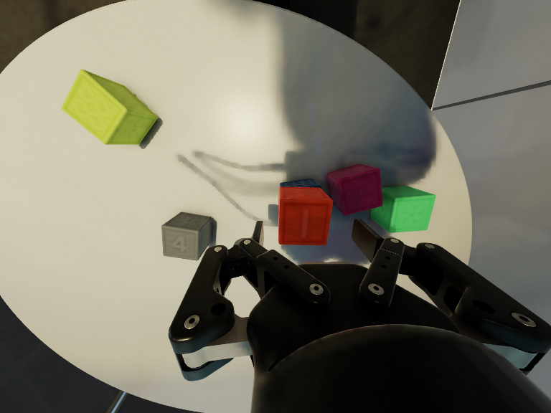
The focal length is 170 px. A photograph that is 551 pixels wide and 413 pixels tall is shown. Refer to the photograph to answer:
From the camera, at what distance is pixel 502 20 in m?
0.585

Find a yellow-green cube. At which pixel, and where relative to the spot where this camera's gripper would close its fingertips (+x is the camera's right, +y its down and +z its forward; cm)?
[87,95], offset (-23.6, -13.8, 1.0)

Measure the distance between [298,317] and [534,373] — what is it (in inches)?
41.72

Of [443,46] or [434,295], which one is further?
[443,46]

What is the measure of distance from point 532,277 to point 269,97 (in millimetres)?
960

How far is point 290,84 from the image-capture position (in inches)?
8.74

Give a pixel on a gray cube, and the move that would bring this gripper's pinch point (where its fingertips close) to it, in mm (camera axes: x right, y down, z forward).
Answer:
(186,237), offset (-162, 29, 71)

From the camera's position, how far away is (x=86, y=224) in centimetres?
29.6

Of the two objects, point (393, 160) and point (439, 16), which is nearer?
point (393, 160)

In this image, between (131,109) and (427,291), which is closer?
(427,291)

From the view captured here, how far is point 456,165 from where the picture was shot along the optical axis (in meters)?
0.258

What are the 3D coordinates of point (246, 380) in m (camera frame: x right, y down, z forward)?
(-0.082, 0.488, 0.464)

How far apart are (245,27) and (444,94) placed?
1.079 meters

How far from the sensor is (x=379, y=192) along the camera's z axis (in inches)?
8.56

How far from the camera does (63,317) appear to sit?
379 mm

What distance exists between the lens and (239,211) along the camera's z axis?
28.6cm

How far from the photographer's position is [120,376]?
46.0 centimetres

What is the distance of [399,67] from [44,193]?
1293mm

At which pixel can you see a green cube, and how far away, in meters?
(413,213), 0.228 meters

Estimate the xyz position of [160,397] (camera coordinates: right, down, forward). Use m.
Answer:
(-0.346, 0.575, 0.497)

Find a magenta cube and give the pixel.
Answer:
(359, 192)
